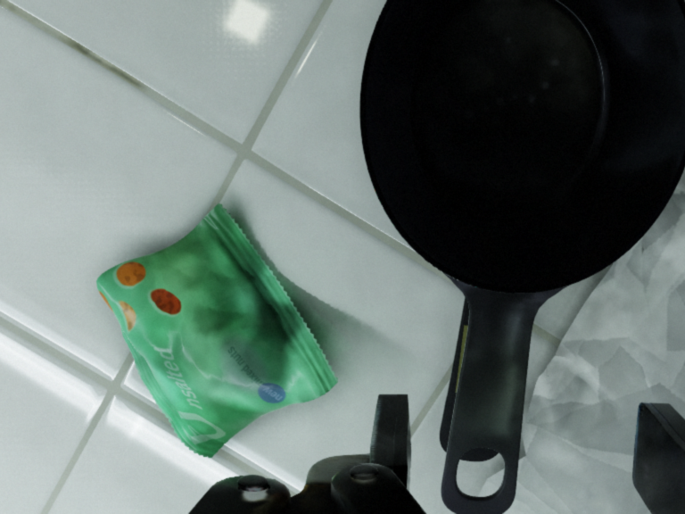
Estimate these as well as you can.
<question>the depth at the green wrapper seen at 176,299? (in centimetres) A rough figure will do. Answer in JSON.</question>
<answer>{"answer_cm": 25}</answer>
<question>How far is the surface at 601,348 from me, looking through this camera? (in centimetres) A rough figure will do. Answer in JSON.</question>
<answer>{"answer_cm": 23}</answer>
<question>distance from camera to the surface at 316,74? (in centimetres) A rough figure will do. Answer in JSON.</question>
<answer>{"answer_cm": 25}</answer>
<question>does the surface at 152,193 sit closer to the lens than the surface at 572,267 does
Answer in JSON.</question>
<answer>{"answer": false}</answer>
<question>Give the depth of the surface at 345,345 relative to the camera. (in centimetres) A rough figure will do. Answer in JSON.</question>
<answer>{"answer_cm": 26}</answer>
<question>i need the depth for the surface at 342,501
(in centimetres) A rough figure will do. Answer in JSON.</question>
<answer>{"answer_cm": 11}</answer>
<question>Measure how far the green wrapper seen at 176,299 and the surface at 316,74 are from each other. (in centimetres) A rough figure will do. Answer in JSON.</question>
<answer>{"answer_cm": 10}</answer>
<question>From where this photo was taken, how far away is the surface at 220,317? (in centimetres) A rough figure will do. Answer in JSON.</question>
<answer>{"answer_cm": 25}</answer>
